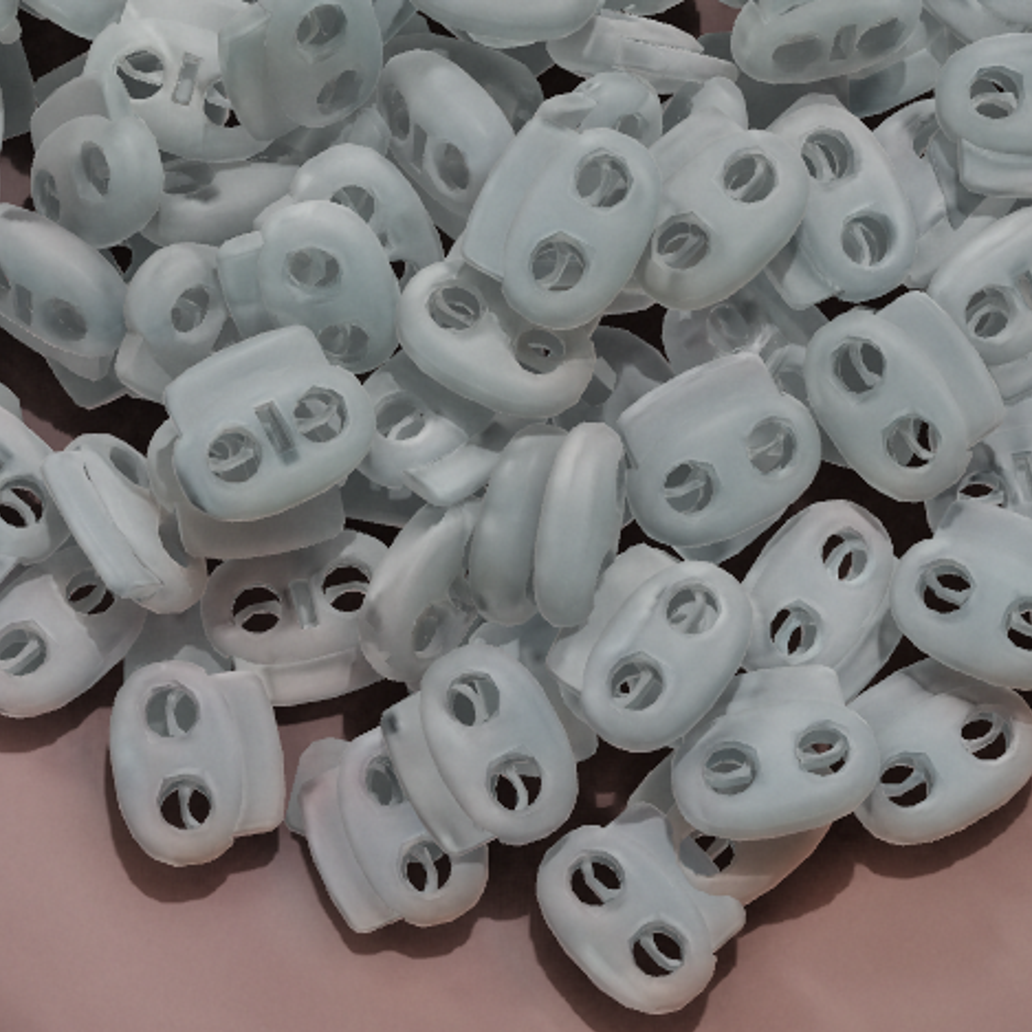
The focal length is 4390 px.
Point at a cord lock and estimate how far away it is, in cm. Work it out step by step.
Location: (432, 755)
Edges: (432, 664), (528, 842)
Apparent size = √((528 − 432)² + (842 − 664)²) = 202 px
Real size ≈ 2.2 cm
Depth = focal length × real size ÷ apparent size = 4390 × 2.2 ÷ 202 = 47.8 cm
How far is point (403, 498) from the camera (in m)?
0.477
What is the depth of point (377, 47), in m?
0.470
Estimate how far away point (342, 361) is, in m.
0.472
